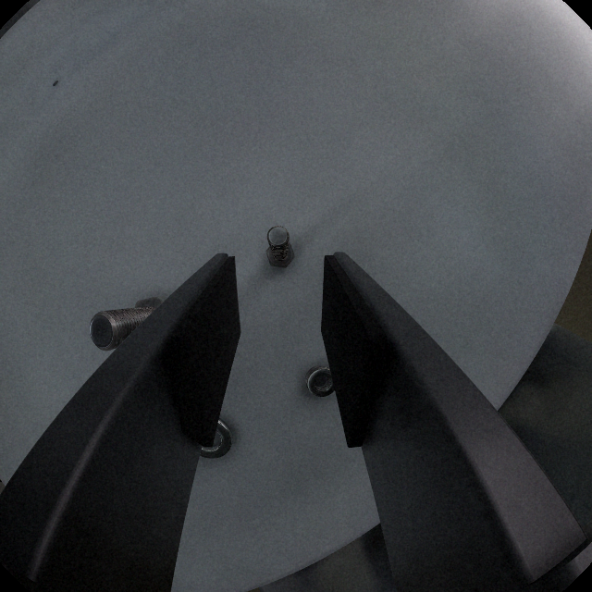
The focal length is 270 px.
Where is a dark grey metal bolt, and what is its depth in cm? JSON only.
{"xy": [275, 235], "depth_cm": 11.5}
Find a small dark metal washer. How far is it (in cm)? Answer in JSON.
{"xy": [323, 371], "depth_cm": 16.8}
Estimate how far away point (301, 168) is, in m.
0.17
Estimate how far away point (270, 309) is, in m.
0.17
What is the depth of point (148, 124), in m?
0.17
